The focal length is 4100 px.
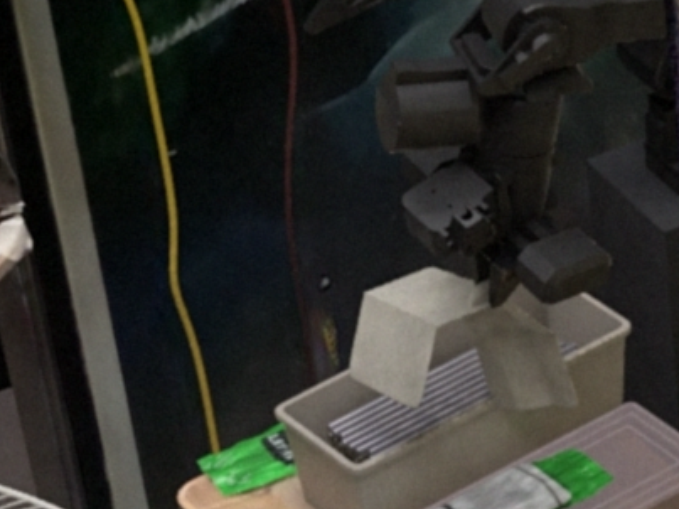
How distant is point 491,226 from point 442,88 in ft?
0.357

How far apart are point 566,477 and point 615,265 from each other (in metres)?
0.481

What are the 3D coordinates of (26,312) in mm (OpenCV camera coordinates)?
(-264, 49, 3454)

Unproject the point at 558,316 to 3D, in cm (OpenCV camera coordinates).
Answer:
(17.8, 5.0, 332.7)

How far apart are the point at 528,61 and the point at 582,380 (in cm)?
43.3

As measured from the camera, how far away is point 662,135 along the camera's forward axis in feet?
11.610

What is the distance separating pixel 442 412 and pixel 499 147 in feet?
1.097

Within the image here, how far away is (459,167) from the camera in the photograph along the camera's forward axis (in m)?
2.981

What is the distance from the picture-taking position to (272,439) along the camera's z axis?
331.4 centimetres

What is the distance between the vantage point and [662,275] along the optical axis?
11.644ft

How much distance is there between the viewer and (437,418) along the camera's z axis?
321.2cm

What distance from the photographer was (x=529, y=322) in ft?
10.188

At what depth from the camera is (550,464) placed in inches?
126.30

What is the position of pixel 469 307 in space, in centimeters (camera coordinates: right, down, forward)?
(9.7, 4.0, 305.8)

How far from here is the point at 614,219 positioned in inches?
142.07

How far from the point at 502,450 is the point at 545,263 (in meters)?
0.315

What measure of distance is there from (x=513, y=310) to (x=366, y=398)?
20.8cm

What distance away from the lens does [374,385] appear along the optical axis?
3093 mm
